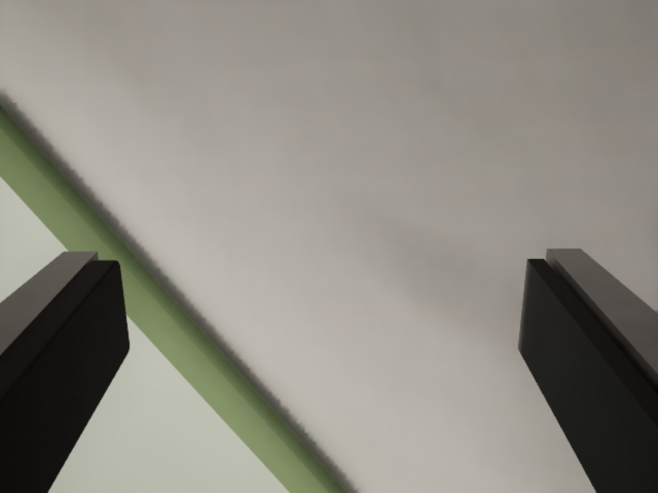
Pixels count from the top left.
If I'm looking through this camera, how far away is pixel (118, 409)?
Around 13.9cm.

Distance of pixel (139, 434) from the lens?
Around 14.0cm.

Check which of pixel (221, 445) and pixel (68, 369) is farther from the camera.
Pixel (221, 445).

